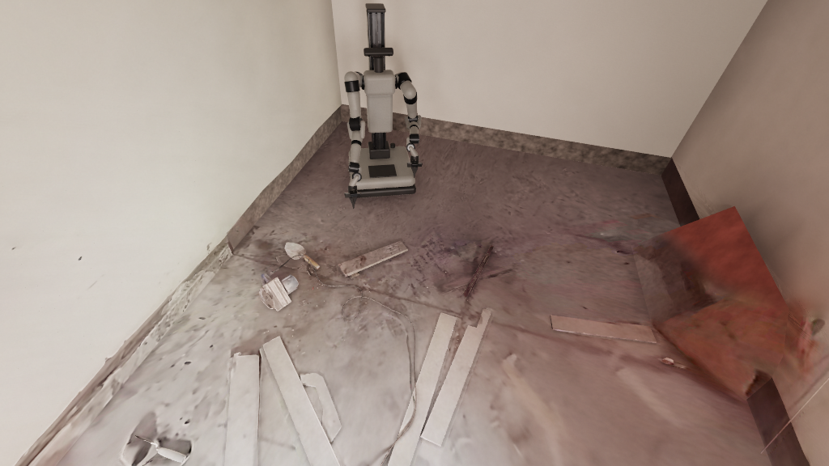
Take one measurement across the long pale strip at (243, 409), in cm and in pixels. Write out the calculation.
Real span ≈ 14.2 cm
Edges: (228, 409), (259, 410)
Span in the image = √((259 − 228)² + (410 − 409)²) = 31 px
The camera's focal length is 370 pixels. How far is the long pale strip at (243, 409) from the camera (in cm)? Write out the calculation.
Distance = focal length × real span ÷ span in the image = 370 × 14.2 ÷ 31 = 169.5 cm
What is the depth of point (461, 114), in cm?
331.3
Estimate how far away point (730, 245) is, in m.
2.083
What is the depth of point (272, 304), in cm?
206.0
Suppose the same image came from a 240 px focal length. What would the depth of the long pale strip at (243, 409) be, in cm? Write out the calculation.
Distance = focal length × real span ÷ span in the image = 240 × 14.2 ÷ 31 = 109.9 cm
